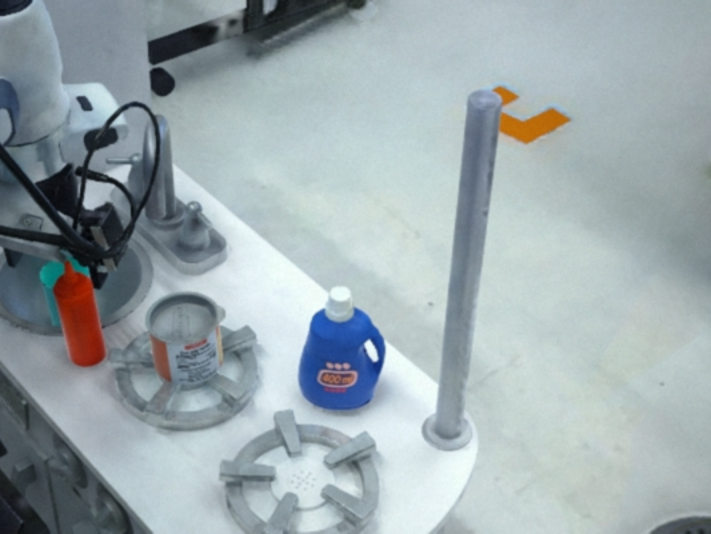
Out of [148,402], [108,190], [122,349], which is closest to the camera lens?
[148,402]

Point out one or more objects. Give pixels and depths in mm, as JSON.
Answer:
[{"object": "blue detergent bottle", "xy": [342, 353], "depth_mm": 1142}, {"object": "faucet handle", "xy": [199, 231], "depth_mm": 1316}, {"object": "metal can", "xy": [199, 362], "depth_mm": 1163}, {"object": "red ketchup bottle", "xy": [82, 351], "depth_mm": 1210}]

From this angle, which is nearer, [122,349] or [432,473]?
[432,473]

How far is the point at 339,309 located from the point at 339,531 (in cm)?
18.7

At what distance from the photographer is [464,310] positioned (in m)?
1.07

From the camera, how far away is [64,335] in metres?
1.21

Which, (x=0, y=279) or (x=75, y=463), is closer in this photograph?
(x=75, y=463)

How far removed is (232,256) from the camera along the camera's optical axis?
1347mm

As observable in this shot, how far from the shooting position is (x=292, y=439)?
113.5 centimetres

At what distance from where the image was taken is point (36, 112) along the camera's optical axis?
43.05 inches

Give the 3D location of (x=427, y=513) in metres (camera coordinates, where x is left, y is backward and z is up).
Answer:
(-0.061, -1.112, -0.209)

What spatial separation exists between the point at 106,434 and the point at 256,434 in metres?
0.13

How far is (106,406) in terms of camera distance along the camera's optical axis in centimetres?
118.8

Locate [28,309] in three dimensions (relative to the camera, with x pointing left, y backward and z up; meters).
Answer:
(0.337, -1.347, -0.043)

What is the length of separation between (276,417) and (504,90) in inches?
54.07

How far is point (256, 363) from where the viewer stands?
1.22 meters

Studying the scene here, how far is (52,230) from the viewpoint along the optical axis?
3.623ft

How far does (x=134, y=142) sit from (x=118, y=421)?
1.284 ft
